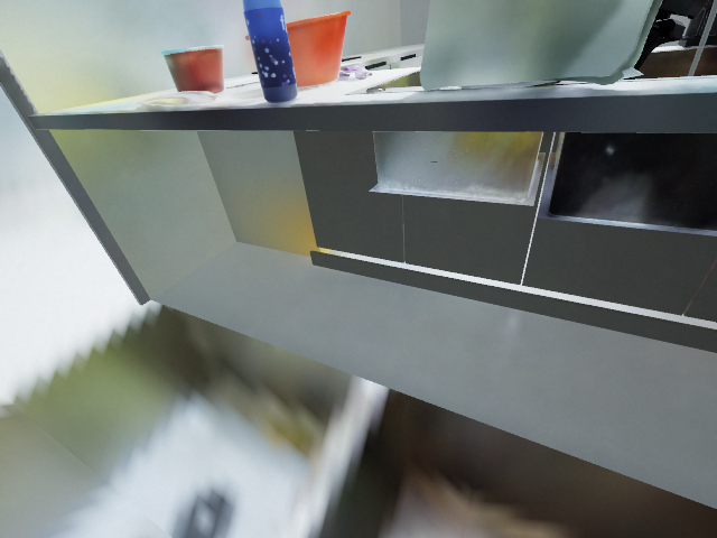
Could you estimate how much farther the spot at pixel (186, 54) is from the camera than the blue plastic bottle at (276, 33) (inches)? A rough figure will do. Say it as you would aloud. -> Eleven inches.
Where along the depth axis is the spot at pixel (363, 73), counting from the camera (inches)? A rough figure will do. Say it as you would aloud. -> Thirty-two inches.
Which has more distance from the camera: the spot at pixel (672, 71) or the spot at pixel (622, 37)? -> The spot at pixel (672, 71).
